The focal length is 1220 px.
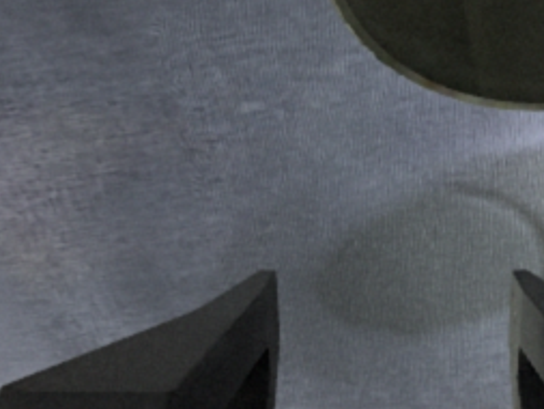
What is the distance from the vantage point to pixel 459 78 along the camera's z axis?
21.9 centimetres

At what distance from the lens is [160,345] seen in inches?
5.78

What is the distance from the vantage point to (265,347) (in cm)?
18.4

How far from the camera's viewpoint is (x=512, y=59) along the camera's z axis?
22.7 centimetres

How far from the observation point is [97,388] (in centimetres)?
12.8

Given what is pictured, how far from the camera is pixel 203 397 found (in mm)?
141

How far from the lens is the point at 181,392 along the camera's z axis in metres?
0.13

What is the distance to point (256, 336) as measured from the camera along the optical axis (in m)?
0.18
